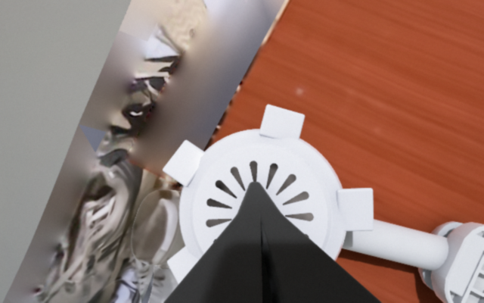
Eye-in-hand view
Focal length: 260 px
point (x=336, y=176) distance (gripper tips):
5 cm
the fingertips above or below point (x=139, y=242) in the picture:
above
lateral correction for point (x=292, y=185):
right
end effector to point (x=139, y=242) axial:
16 cm
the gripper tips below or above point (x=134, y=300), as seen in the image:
above
